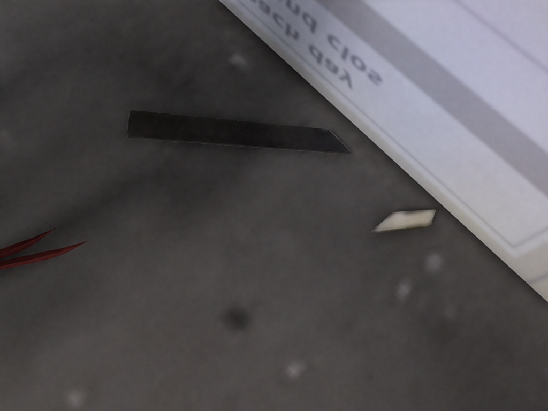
The range from the camera to pixel 242,18 is 25 centimetres.
In this image, the depth of the paper scrap near 423,217 is roughly 21 centimetres.
The paper scrap near 423,217 and the small dark strip near 274,133 sit about 8 centimetres from each other.
The offset in depth of pixel 427,225 relative to pixel 474,128 is 3 centimetres.
